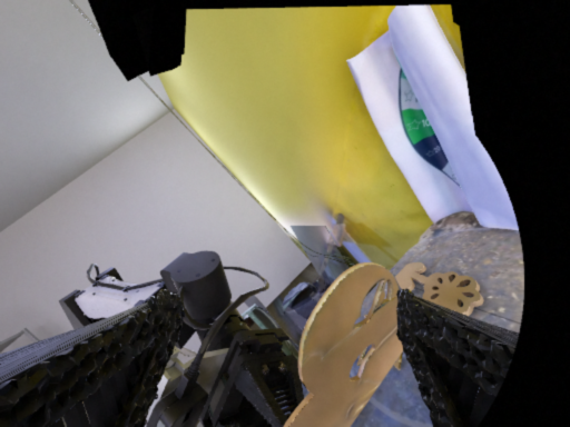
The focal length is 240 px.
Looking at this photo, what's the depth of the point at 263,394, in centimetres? 20.0
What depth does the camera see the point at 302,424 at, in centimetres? 16.3
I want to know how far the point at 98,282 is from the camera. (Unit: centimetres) 42.0
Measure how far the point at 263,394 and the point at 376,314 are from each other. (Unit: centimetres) 11.8
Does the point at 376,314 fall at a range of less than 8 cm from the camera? no
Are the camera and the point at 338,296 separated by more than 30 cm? no
